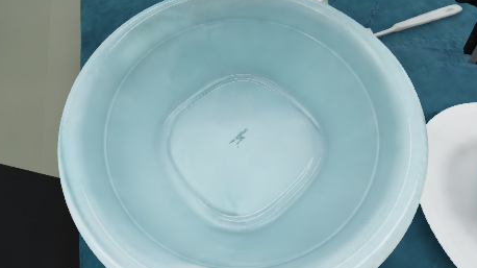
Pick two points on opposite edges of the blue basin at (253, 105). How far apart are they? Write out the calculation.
Physical size: about 23.8 cm
Edge pixels: (58, 153), (428, 153)
Apparent size = 428 - 58 = 370 px
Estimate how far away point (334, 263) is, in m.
0.111
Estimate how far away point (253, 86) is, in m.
0.269
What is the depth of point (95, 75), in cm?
16.8
